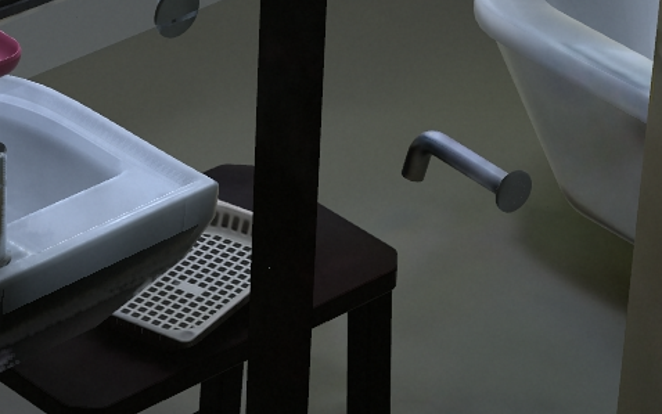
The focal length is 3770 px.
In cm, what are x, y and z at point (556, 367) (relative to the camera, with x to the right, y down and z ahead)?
(31.0, 22.1, 518.4)

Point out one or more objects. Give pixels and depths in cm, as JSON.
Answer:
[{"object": "bent metal pipe", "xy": [477, 171], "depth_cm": 443.3}]

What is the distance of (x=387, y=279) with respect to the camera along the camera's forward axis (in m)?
4.449

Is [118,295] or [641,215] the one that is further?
[641,215]

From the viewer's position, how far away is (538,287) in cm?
535.4

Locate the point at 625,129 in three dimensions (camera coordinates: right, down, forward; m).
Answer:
(0.399, -0.105, 5.105)

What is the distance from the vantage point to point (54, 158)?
4154 mm

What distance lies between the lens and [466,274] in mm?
5374

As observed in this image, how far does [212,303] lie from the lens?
14.310ft

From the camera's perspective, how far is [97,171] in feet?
13.500

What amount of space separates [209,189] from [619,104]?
115.8 centimetres

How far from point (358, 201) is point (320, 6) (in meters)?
1.662

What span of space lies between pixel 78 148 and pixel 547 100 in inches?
48.29

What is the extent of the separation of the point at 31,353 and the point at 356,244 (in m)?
0.590

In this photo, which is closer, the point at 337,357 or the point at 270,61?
the point at 270,61

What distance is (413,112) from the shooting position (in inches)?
226.61

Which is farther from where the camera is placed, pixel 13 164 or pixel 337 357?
pixel 337 357

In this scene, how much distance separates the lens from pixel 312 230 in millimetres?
4024
